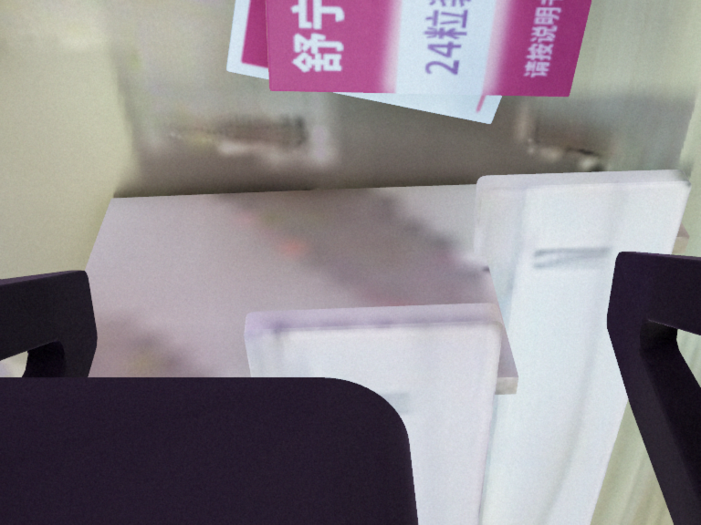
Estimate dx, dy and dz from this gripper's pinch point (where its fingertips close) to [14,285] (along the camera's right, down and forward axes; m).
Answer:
(-0.045, -0.003, -0.030)

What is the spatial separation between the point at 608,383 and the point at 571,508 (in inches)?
3.42

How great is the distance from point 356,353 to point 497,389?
4.7 centimetres

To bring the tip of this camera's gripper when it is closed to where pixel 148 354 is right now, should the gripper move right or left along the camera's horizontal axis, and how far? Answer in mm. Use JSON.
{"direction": "left", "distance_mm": 60}

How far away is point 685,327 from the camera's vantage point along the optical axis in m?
0.10

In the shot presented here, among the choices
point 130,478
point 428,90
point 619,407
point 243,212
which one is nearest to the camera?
point 130,478

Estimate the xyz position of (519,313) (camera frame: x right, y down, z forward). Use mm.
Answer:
(60, 18, 271)

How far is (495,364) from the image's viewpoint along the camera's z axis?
0.20 metres

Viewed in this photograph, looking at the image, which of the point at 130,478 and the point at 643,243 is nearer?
the point at 130,478

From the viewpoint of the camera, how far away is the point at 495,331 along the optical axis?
0.629 feet

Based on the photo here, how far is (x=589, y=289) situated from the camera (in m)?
0.26

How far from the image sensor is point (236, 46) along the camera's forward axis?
205 millimetres

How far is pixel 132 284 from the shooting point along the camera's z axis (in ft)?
0.82

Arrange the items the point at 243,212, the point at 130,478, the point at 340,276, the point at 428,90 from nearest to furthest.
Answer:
the point at 130,478 → the point at 428,90 → the point at 340,276 → the point at 243,212

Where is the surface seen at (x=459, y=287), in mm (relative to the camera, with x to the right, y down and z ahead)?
(34, 8, 242)

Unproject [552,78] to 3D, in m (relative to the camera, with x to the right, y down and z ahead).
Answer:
(0.050, -0.045, 0.189)

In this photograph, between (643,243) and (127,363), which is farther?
(643,243)

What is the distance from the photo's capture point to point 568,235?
0.25 m

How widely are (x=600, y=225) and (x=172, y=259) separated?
0.462ft

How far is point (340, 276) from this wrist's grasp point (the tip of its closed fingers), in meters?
0.12

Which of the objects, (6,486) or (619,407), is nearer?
(6,486)

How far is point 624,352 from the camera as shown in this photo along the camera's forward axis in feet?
0.41

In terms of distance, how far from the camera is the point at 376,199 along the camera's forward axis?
28.0 cm

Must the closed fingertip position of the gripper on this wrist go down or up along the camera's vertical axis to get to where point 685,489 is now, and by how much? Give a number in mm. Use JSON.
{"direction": "down", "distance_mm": 25}

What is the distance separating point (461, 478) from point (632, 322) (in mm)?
125

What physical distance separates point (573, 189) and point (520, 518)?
0.610ft
